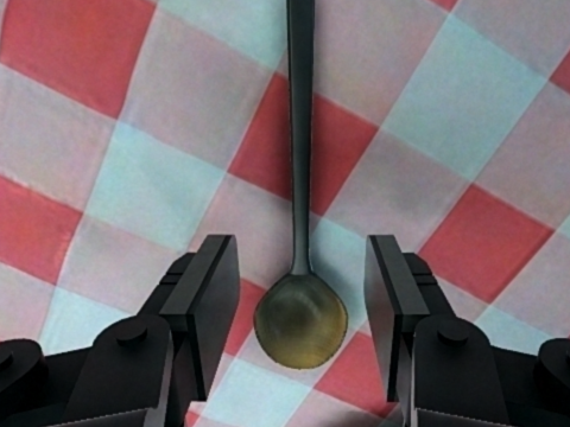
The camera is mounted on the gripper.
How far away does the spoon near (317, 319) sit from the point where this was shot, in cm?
16

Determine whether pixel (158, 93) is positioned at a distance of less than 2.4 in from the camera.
no

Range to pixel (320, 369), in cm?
18

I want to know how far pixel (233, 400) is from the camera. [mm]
191

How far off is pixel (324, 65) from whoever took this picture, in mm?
127

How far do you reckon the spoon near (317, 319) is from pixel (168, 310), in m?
0.10

